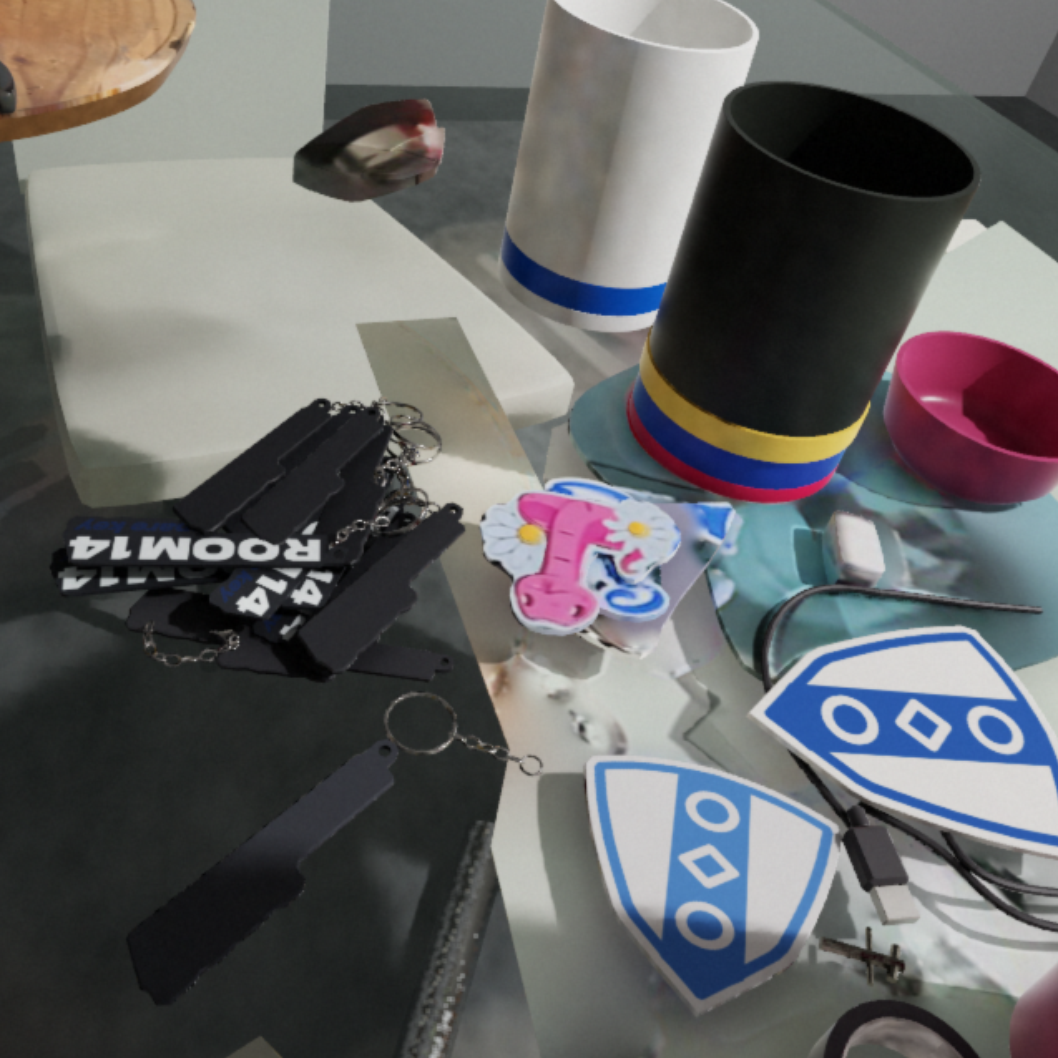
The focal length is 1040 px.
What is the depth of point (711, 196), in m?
0.410
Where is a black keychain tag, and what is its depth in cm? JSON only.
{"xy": [344, 623], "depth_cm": 36.0}
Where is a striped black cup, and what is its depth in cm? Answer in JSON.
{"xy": [783, 261], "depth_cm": 39.3}
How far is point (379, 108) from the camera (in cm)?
67.6
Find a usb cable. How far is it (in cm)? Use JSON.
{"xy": [891, 899], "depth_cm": 32.9}
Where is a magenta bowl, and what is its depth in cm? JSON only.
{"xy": [969, 444], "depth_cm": 46.5}
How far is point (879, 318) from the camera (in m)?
0.407
